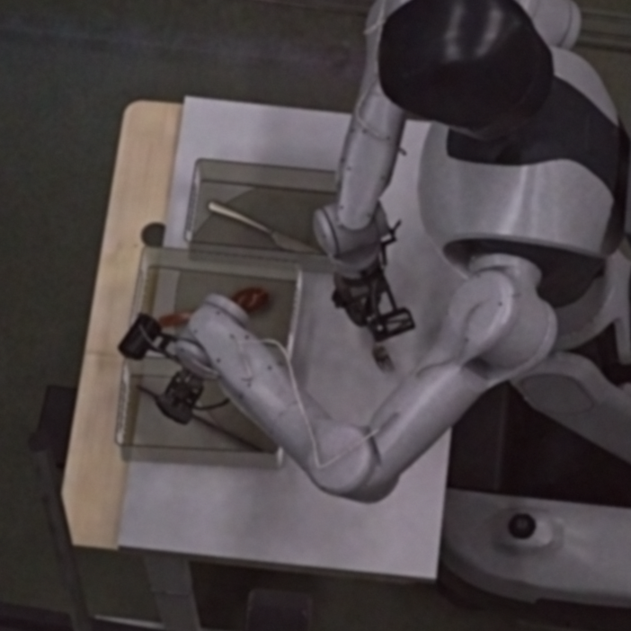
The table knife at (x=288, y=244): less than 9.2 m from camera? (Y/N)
Y.
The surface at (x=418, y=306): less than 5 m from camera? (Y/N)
Y.
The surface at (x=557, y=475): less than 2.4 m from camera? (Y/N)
N.
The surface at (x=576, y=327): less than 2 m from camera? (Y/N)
N.
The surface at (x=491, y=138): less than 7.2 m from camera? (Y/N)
Y.
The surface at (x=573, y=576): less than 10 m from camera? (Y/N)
Y.
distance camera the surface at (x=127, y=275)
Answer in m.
4.22
